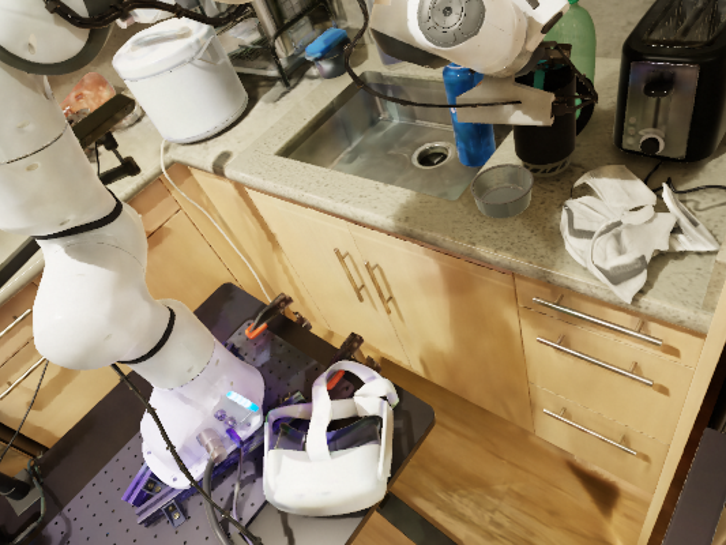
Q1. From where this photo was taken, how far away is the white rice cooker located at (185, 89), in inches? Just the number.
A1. 50.7

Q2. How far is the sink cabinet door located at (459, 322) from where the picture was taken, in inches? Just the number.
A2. 45.0

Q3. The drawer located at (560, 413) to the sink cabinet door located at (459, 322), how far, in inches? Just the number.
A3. 12.0

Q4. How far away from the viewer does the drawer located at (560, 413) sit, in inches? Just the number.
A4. 44.2

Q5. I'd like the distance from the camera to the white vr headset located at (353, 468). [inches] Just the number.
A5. 27.1

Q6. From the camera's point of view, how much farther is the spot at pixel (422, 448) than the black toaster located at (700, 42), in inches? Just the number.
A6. 33.4

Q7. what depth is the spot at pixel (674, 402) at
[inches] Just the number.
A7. 33.9

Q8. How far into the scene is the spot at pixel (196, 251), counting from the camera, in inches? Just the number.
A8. 62.9

